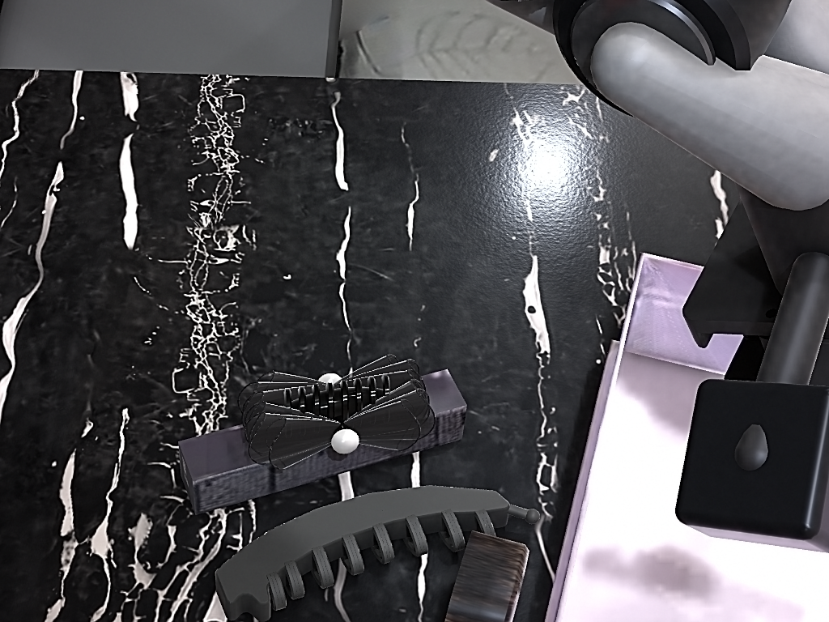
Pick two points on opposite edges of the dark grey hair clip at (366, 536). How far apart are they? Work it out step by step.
Physical size: about 11.4 cm
Endpoints: (216, 592), (495, 490)
Apparent size = sqrt((495 - 216)^2 + (592 - 490)^2) = 297 px
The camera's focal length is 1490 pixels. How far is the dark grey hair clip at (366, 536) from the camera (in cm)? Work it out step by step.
Depth = focal length * physical size / apparent size = 1490 * 11.4 / 297 = 57.2 cm
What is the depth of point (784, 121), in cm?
39.9
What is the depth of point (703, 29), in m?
0.391
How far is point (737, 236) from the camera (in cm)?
48.9
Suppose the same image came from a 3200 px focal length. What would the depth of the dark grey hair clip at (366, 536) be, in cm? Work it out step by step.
Depth = focal length * physical size / apparent size = 3200 * 11.4 / 297 = 122.8 cm
